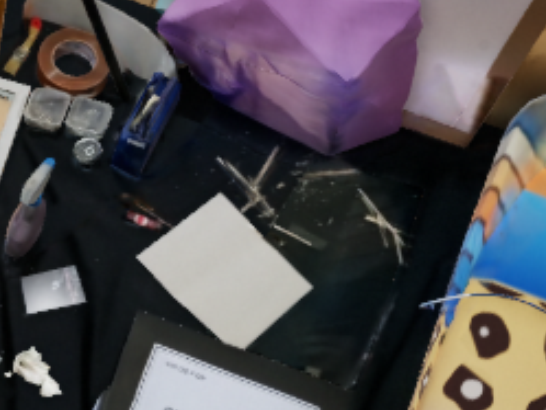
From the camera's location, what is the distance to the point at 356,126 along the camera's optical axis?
8.193ft

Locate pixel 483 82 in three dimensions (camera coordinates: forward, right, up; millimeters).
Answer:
(2487, 378, 223)

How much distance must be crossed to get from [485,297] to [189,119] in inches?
25.57

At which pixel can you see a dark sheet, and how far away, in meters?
[332, 308], 2.420 meters

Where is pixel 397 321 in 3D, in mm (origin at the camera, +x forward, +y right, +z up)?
(2438, 219, -206)

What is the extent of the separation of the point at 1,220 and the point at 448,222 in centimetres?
82.7

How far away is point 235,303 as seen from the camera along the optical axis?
2381 mm

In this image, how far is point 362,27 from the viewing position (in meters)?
2.32

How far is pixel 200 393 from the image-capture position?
2298mm

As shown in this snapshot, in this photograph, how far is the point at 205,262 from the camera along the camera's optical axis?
2405 millimetres

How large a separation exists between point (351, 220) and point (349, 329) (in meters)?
0.22

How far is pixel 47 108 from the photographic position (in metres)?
2.44

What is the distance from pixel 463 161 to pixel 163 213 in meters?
0.60

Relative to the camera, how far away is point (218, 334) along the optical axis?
7.704 ft

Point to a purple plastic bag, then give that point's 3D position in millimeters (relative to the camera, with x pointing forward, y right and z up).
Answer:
(281, 12), at (2280, 15, 326)

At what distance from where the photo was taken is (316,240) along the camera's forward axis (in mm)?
2474
